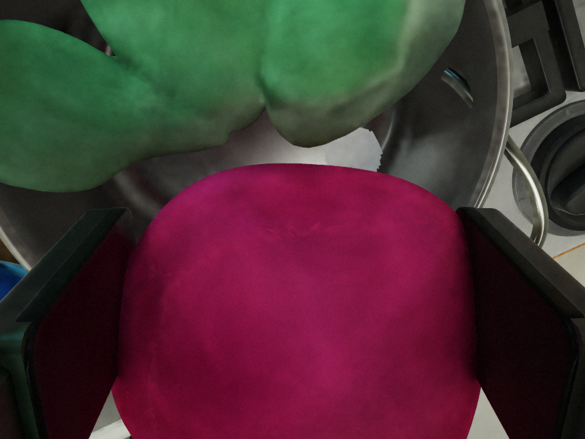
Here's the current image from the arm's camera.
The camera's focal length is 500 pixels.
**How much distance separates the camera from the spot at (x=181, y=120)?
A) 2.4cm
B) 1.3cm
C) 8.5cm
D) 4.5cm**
C

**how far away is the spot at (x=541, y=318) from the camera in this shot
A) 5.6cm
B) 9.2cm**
A

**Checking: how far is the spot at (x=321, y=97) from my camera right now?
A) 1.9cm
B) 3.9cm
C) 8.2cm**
C

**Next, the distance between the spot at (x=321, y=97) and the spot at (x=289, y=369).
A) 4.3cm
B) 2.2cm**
A

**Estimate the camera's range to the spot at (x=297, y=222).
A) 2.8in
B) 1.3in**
A

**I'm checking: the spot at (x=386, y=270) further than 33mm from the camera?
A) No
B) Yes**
B

